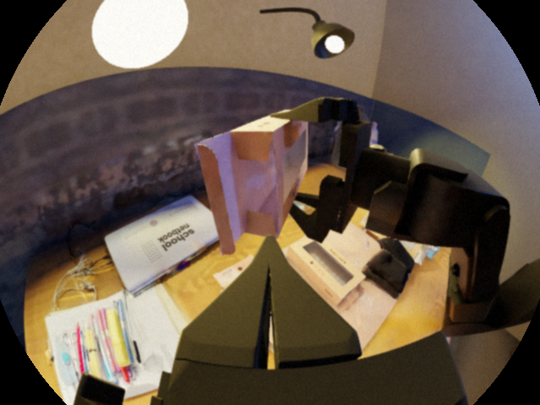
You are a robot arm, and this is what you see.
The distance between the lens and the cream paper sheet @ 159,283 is 35.7 centimetres.
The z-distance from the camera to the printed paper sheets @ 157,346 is 24.5 centimetres.
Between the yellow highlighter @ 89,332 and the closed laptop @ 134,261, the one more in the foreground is the yellow highlighter.
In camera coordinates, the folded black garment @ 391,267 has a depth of 40.9 centimetres.
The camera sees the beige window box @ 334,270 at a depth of 41.0 centimetres.
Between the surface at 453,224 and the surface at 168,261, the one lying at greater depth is the surface at 168,261.
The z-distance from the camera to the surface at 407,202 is 12.6 centimetres.
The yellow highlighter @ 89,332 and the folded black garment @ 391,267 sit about 67.4 centimetres from each other.
